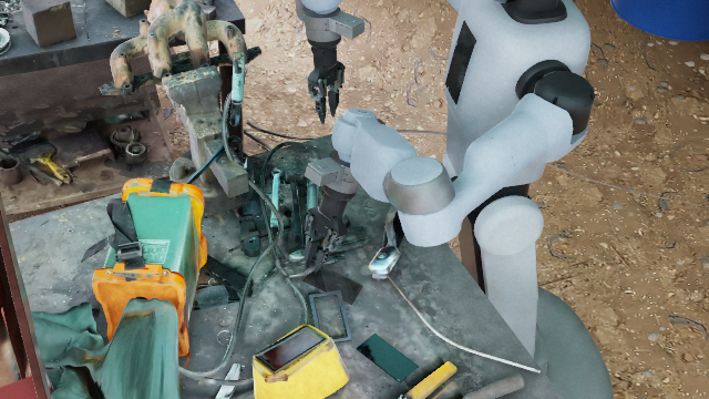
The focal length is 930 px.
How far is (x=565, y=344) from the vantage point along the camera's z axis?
8.002ft

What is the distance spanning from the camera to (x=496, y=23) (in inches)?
64.90

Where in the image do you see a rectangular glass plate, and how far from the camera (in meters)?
[392,361], 1.702 meters

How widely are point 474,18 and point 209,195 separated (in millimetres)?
662

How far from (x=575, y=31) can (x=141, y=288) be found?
87.6 centimetres

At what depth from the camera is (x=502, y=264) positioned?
2.013m

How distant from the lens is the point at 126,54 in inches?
76.40

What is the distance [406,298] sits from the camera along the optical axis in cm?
178.2

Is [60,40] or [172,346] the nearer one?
[172,346]

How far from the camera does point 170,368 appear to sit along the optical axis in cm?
157.4

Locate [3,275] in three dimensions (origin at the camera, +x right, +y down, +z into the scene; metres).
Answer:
(-0.417, 0.090, 1.107)

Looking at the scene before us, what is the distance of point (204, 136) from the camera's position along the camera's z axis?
189.9 cm

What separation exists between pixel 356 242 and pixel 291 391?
16.40 inches

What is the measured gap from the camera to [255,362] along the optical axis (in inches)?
62.85

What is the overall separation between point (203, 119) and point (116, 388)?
0.617 metres

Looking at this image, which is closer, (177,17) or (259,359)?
(259,359)

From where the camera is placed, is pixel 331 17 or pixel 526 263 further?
pixel 526 263

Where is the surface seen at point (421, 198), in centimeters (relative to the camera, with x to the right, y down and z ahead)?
(9.8, -0.1, 135.9)

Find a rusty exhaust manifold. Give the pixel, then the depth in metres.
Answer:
[173,18], 1.962 metres
